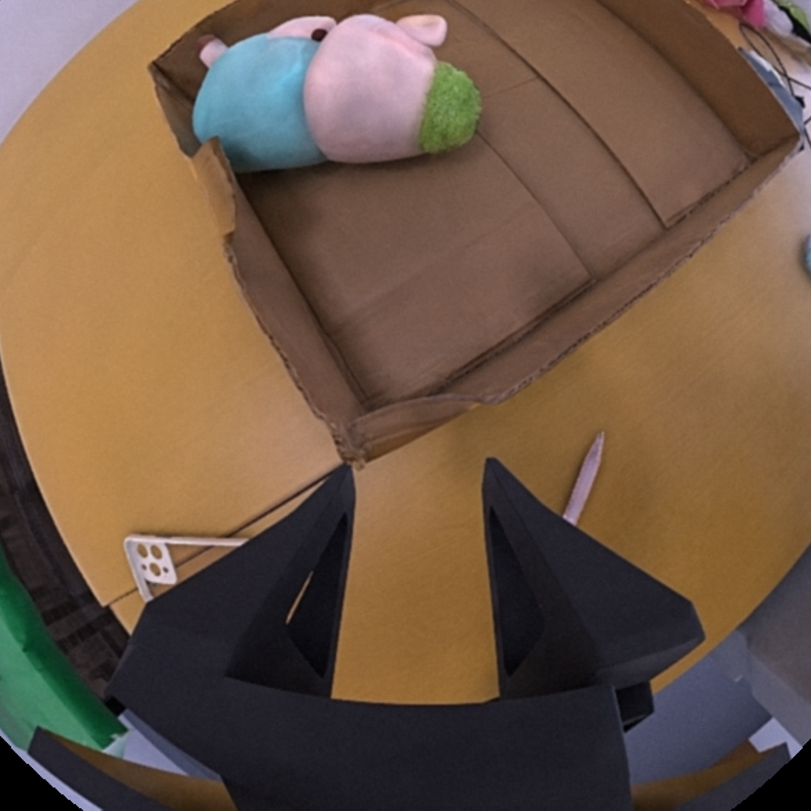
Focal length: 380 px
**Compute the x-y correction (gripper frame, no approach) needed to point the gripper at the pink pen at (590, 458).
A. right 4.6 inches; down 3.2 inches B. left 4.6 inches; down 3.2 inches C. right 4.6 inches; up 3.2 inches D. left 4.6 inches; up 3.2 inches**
A

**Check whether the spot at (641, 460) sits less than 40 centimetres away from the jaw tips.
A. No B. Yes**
B

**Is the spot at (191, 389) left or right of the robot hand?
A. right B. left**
B

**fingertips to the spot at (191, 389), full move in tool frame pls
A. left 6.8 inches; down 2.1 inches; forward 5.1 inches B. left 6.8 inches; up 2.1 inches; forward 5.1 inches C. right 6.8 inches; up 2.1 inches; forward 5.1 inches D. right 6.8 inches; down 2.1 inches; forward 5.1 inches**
A

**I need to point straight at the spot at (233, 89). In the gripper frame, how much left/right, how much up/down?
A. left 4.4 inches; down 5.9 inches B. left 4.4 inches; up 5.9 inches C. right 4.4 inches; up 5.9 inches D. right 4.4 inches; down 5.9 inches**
B

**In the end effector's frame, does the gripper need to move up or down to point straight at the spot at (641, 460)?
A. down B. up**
A

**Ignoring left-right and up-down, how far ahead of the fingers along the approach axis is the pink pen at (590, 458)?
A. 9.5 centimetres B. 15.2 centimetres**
A

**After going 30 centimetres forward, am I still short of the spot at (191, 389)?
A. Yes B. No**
B

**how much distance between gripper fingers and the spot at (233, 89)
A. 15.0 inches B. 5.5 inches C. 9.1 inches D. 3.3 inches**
C

